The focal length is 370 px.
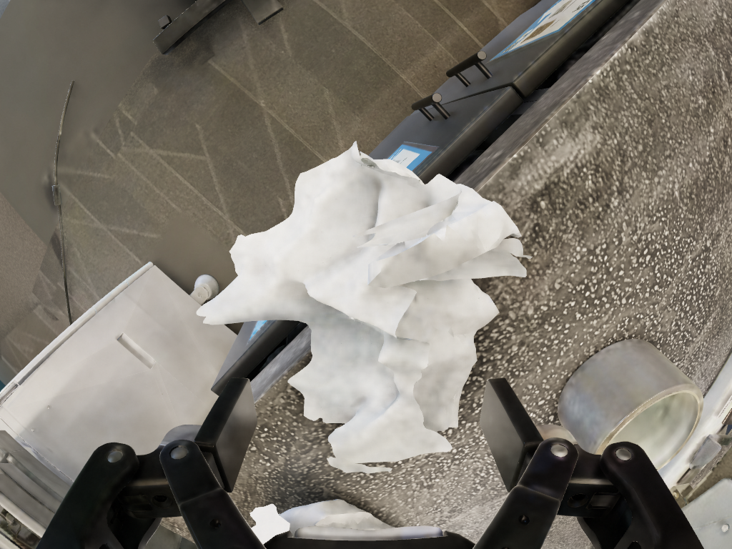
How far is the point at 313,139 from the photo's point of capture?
946 millimetres

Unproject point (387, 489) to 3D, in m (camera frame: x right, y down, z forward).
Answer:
(0.014, 0.141, 0.217)

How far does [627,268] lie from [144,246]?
47.37 inches

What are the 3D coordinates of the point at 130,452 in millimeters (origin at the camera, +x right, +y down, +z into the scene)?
(-63, 47, 78)

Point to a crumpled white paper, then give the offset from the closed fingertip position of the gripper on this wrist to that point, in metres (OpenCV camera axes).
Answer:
(390, 391), offset (0.010, 0.010, 0.025)

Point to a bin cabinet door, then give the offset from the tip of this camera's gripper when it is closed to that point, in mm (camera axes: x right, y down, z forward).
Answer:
(443, 151), offset (68, -152, 176)

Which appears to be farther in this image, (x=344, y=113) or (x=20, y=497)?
(x=344, y=113)

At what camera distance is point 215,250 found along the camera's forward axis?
1045 millimetres

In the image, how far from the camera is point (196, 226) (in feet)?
3.33

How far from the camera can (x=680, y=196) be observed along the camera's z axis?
15.2cm

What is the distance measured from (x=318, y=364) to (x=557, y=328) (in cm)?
12.4

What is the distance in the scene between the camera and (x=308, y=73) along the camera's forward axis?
88.0 cm

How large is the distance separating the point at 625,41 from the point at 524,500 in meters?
0.20

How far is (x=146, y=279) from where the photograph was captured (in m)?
0.92

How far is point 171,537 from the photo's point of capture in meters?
0.39

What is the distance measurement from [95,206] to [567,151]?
1276 millimetres

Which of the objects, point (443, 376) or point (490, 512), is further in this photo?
point (490, 512)

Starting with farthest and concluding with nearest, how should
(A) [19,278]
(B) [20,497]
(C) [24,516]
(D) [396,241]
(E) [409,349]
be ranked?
1. (A) [19,278]
2. (B) [20,497]
3. (C) [24,516]
4. (E) [409,349]
5. (D) [396,241]

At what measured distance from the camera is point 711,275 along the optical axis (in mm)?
171
